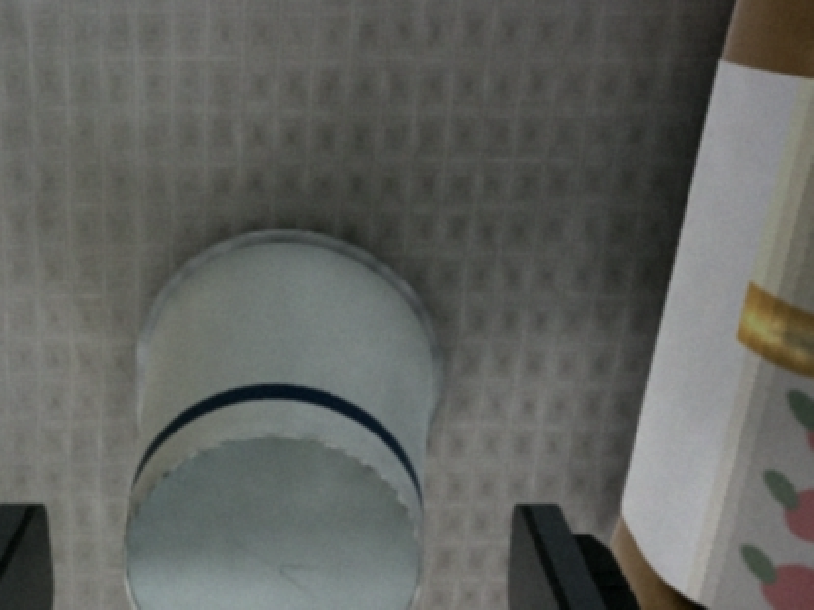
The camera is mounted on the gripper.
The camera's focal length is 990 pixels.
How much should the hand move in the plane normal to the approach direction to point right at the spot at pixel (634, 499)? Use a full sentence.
The in-plane displacement from the gripper axis to the spot at pixel (634, 499) amounts to 80mm right and 21mm down.

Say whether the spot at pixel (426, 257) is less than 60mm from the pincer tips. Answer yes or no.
No

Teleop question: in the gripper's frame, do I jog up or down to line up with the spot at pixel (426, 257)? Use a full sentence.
In gripper coordinates, the vertical direction toward the spot at pixel (426, 257) is up.

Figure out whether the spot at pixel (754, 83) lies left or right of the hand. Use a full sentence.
For alignment with the spot at pixel (754, 83), the direction of travel is right.

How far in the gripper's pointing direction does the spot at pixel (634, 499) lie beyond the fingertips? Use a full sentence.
The fingertips would draw level with the spot at pixel (634, 499) after a forward move of 50mm.

